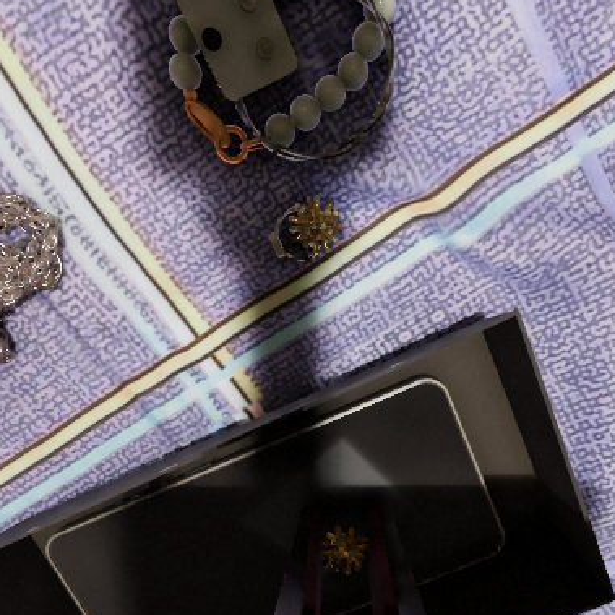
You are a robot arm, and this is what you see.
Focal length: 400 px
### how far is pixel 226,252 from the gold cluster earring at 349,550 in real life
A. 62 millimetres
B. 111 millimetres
B. 111 millimetres

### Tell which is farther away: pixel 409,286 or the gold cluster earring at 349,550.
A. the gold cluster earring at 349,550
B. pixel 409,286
B. pixel 409,286

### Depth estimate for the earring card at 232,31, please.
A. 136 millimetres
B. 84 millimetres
A. 136 millimetres

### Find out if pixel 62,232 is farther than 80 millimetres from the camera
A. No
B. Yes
B. Yes

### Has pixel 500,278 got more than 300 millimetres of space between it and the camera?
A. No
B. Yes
A. No

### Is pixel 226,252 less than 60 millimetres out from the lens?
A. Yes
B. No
B. No

